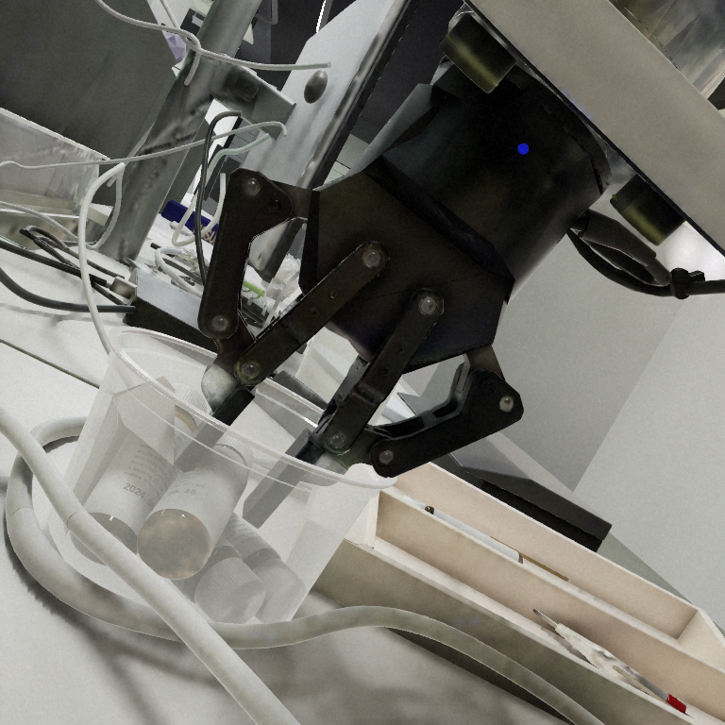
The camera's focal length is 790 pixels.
Weighing the spot at pixel [156, 75] against the dark flat slab at pixel [510, 463] for camera distance, the nearer is the dark flat slab at pixel [510, 463].
Seen from the camera, the spot at pixel [379, 7] lies at a depth of 84.8 centimetres.
In this image, the depth of the spot at pixel [547, 598] is roughly 44.0 centimetres.
Measured from the camera, the farther of the spot at pixel [499, 299] and the spot at pixel [608, 109] is the spot at pixel [499, 299].
